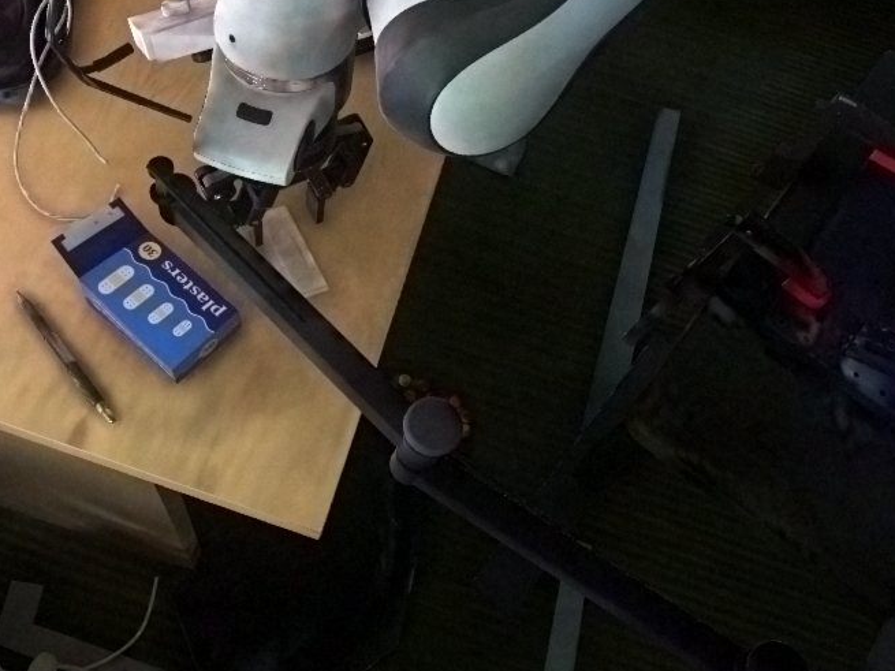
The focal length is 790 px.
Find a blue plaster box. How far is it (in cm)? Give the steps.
Pixel: (174, 297)
Edge pixels: (72, 221), (212, 353)
Apparent size = √((212 - 72)² + (353 - 221)²) = 192 px
True size ≈ 14.8 cm
Distance from the camera = focal length × true size / apparent size = 790 × 14.8 / 192 = 60.9 cm
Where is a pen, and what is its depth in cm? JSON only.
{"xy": [75, 369], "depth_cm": 61.6}
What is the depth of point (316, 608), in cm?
116.9
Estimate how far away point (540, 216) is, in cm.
166.7
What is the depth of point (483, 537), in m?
1.38
